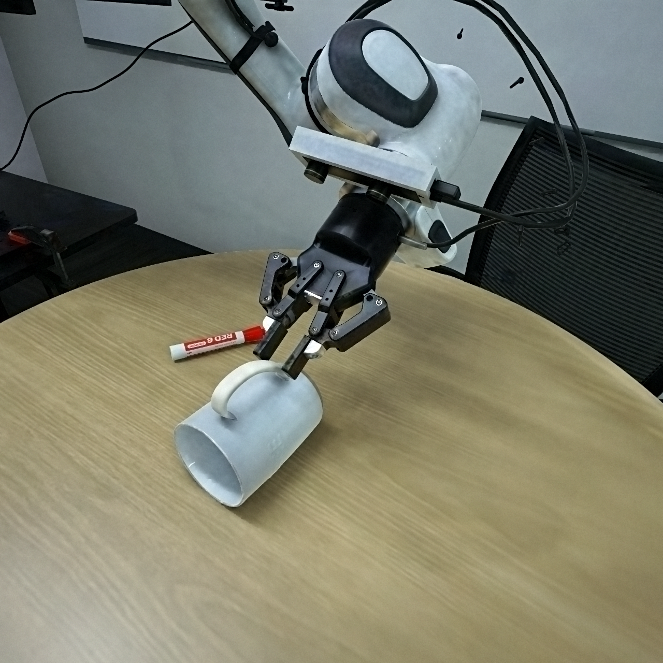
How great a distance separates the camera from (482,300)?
71.7 cm

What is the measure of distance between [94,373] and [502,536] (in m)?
0.474

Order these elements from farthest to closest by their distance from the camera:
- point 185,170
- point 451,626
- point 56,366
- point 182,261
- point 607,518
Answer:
point 185,170 > point 182,261 > point 56,366 > point 607,518 > point 451,626

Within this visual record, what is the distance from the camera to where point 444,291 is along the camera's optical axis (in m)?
0.730

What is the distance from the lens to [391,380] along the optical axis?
1.835 ft

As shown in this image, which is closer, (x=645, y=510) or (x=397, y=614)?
(x=397, y=614)

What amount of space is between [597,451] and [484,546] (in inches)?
7.57

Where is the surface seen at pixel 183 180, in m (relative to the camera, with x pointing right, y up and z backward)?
(-0.621, 0.634, -1.887)

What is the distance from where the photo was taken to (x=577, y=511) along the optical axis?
0.436 meters

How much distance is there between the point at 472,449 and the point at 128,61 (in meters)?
1.913

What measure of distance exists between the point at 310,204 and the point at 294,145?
1.289 meters

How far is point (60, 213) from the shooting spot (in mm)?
811

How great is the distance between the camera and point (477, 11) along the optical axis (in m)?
1.089

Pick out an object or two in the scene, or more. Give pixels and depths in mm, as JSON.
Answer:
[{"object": "white mug", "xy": [264, 435], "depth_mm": 388}, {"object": "red marker", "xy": [193, 347], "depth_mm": 557}]

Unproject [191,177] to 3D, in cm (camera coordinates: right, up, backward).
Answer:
(-57.7, 63.5, -185.6)

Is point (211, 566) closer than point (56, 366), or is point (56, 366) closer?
point (211, 566)

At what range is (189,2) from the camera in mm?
438

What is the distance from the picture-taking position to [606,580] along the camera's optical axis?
0.386m
